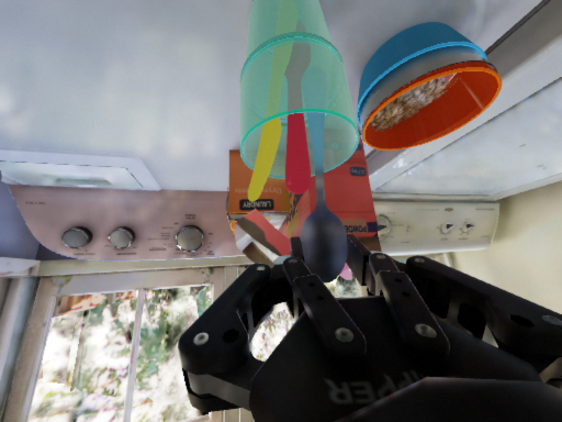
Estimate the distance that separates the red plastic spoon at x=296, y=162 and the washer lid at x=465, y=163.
51.8 cm
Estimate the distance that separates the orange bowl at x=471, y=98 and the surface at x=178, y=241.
59.6 cm
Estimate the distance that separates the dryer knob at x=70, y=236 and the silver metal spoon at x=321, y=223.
59.0 cm
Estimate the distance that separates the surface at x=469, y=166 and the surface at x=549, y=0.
33.9 cm
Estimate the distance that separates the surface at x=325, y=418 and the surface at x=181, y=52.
29.0 cm
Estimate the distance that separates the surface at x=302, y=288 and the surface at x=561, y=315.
9.1 cm
